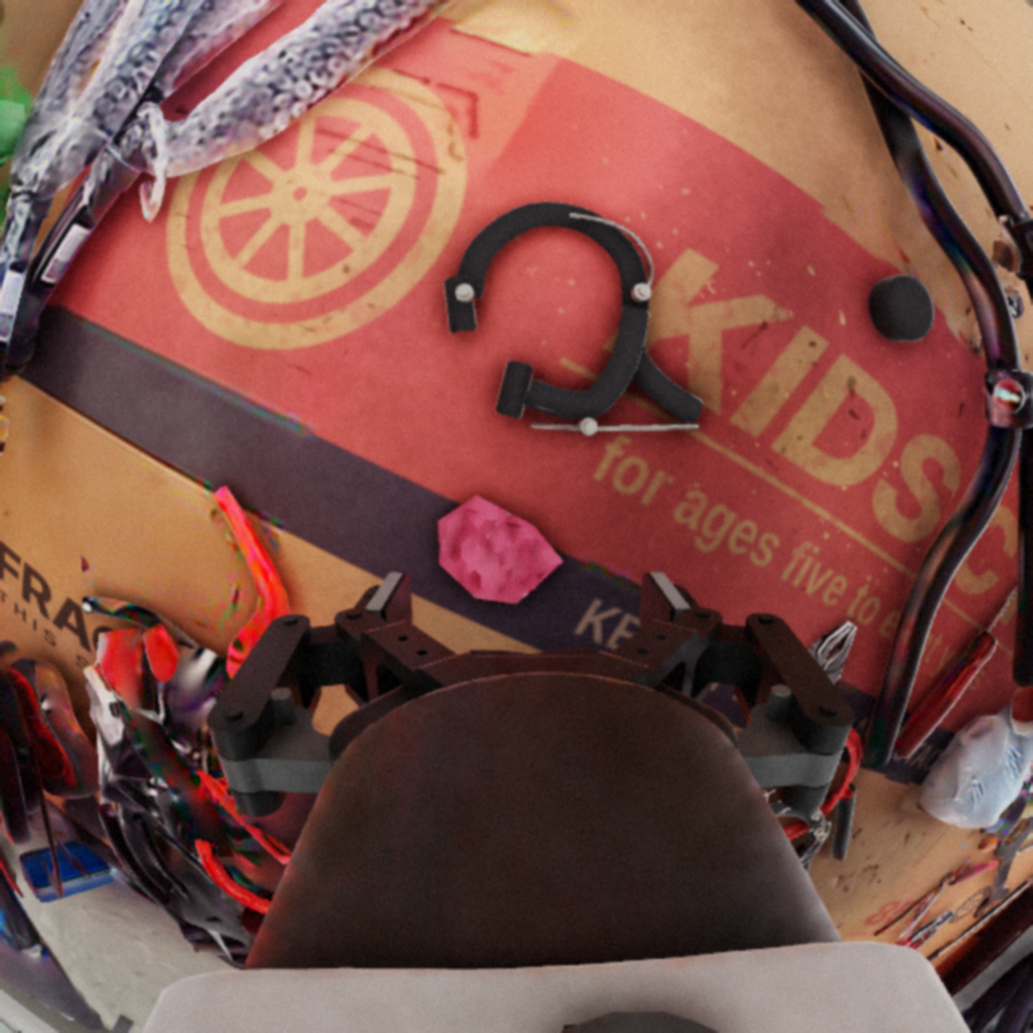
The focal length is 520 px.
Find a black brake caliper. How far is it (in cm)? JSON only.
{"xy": [562, 215], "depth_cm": 21.4}
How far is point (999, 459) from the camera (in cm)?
19.3
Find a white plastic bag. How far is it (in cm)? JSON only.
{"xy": [983, 761], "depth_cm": 25.8}
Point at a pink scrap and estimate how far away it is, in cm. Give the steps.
Location: (510, 551)
Opposite edges: (453, 511), (531, 590)
Size in pixels = √((531 − 453)² + (590 − 511)²) = 111 px
True size ≈ 5.4 cm
Distance = focal length × true size ÷ size in pixels = 520 × 5.4 ÷ 111 = 25.3 cm
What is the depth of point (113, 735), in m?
0.249
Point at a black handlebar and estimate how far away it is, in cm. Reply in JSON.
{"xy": [964, 255], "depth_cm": 17.5}
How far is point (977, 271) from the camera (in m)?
0.174
